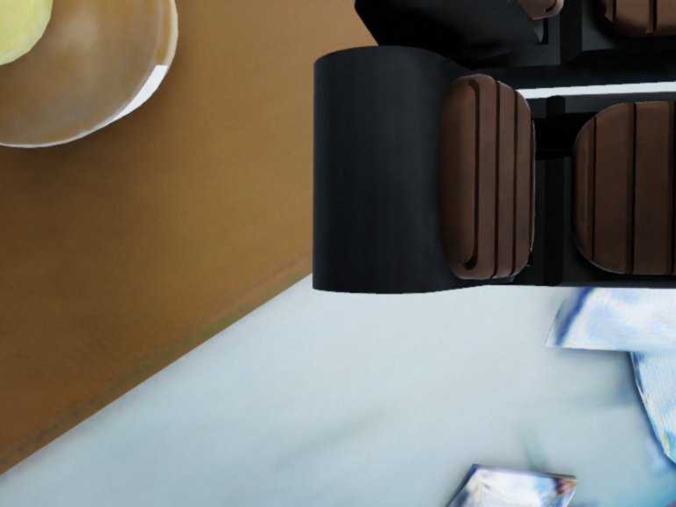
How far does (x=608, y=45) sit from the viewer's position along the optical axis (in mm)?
66

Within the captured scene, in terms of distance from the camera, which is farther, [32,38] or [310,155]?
[310,155]

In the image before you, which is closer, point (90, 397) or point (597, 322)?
point (90, 397)

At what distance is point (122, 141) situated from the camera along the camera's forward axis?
0.778 feet

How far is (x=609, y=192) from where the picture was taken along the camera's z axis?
65 millimetres

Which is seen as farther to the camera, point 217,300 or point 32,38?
point 217,300

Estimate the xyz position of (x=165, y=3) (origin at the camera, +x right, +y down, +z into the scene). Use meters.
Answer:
(-0.046, -0.066, 0.164)

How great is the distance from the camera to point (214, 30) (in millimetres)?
233

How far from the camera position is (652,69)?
0.072 metres

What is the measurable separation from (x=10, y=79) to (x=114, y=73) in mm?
22

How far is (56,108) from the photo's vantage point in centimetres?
13.6

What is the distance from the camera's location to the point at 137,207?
24.5 cm

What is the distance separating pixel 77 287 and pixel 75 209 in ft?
0.106

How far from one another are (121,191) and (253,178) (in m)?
0.052

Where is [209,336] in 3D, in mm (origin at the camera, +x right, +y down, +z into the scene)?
(-55, 35, 264)

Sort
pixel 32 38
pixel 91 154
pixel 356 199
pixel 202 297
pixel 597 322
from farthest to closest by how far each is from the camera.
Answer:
pixel 597 322 > pixel 202 297 > pixel 91 154 > pixel 32 38 > pixel 356 199

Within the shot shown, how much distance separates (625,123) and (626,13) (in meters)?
0.011

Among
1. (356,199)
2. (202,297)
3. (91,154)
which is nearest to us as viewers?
(356,199)

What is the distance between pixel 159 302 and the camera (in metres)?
0.256

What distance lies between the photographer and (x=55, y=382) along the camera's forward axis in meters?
0.258

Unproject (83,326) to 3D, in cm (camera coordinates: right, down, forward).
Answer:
(-10.5, 3.0, 25.3)

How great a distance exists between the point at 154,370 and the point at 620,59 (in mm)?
235

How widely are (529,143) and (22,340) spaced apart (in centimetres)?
24.4
